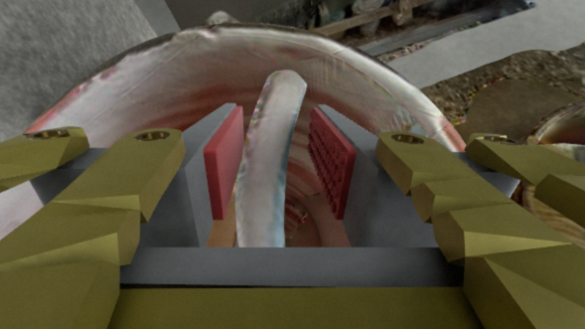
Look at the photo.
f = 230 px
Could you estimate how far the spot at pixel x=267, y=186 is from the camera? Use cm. 9.4cm
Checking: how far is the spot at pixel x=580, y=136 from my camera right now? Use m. 0.268m
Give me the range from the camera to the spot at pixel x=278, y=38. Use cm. 13.8cm
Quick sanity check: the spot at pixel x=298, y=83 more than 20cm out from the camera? no
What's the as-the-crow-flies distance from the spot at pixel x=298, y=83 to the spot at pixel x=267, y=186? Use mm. 59mm
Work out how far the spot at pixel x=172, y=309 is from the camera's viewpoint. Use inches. 0.7in
